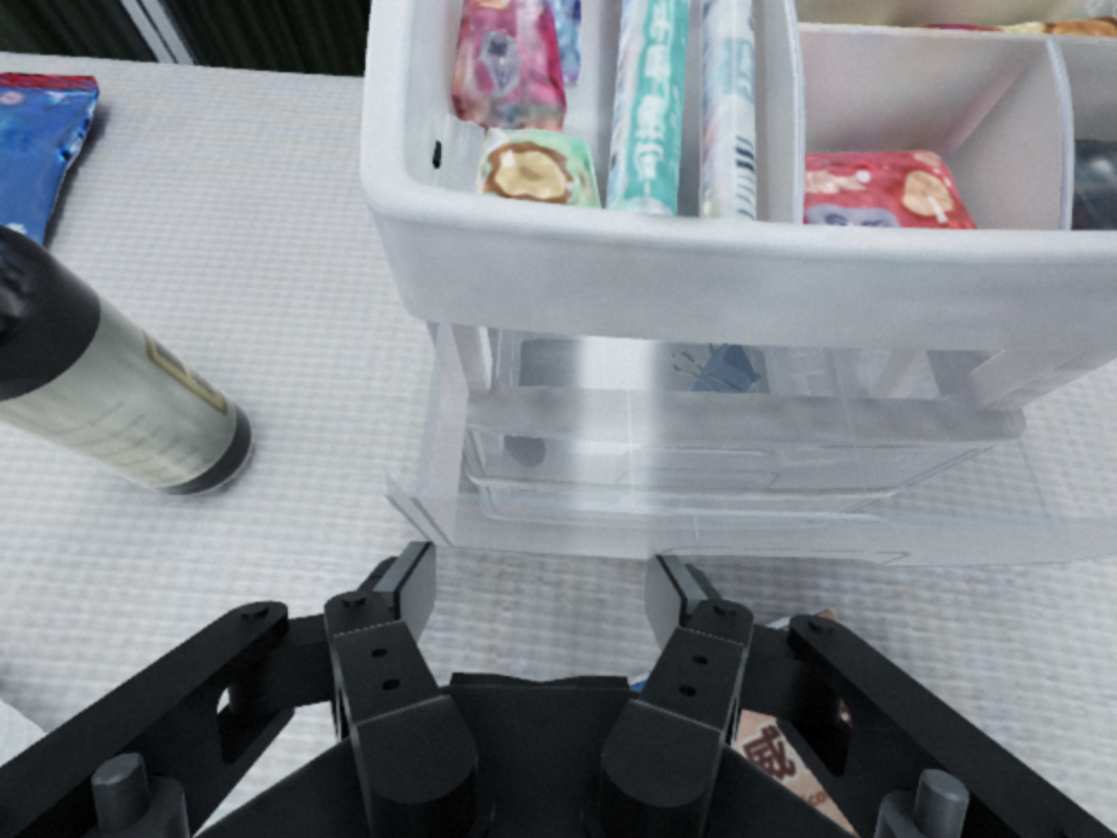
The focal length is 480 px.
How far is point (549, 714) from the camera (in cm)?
7.4
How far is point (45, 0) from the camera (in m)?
0.60
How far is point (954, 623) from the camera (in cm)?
27.4
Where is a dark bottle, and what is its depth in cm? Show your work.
Pixel: (66, 369)
Edge pixels: (26, 432), (91, 286)
Span in pixels = √((91 - 26)² + (432 - 286)²) = 160 px
Real span ≈ 6.7 cm
Depth = focal length · real span / span in pixels = 480 · 6.7 / 160 = 20.1 cm
